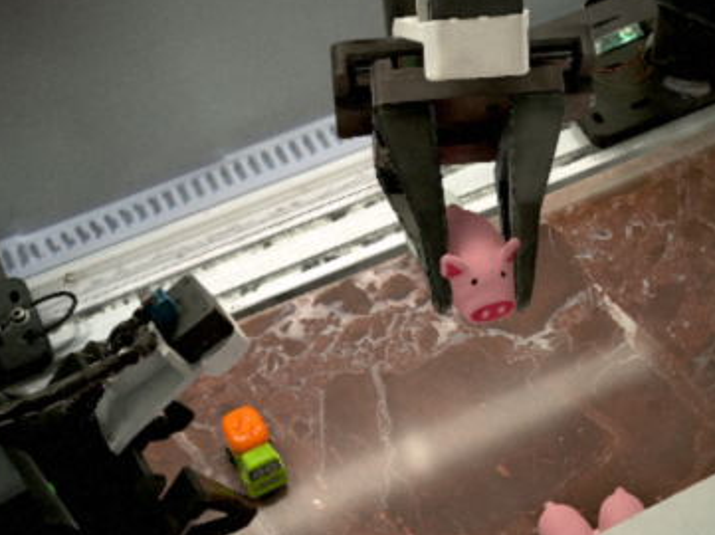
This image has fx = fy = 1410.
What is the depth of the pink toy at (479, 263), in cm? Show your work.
True size ≈ 4.3 cm
Endpoints: (477, 322), (481, 216)
Size in pixels = √((481 − 477)² + (322 − 216)²) = 106 px
Depth = focal length × true size / size in pixels = 1410 × 4.3 / 106 = 57.2 cm
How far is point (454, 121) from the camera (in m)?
0.576
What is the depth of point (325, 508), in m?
0.878
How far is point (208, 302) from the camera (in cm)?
71.3
